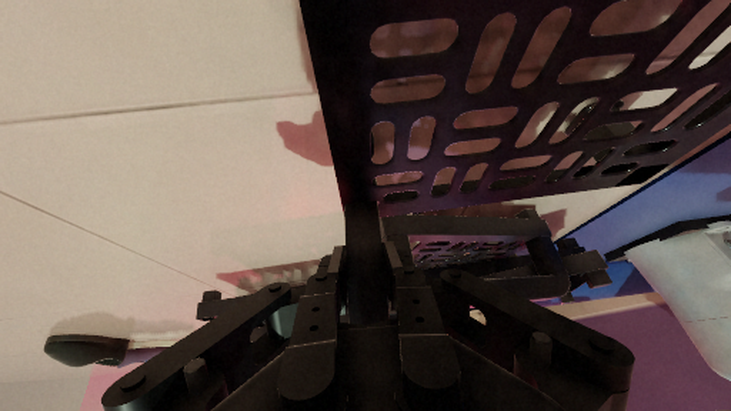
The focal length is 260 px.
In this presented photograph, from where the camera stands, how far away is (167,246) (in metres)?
0.309

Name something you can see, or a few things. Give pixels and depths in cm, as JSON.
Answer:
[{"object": "dark shoe", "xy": [67, 344], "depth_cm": 63.0}]

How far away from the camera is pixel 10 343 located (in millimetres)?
641

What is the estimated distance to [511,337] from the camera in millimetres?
82

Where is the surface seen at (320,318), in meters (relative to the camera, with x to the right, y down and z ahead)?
(-0.013, 0.034, 0.078)

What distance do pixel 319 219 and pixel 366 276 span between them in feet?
0.547

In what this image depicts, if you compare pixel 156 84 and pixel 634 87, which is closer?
pixel 634 87

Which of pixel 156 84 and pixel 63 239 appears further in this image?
pixel 63 239

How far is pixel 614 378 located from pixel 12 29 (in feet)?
0.813

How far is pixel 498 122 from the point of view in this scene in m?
0.203

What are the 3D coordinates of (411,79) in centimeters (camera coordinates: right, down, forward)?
(2.8, -7.7, 16.1)

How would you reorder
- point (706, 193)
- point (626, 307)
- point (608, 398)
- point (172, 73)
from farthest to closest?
point (626, 307) > point (706, 193) > point (172, 73) > point (608, 398)

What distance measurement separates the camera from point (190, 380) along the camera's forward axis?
0.069 metres

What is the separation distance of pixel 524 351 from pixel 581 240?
54.8cm

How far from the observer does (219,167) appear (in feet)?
0.677

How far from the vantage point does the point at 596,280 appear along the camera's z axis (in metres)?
0.294

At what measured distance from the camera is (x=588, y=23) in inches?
3.41

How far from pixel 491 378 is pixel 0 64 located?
0.239m
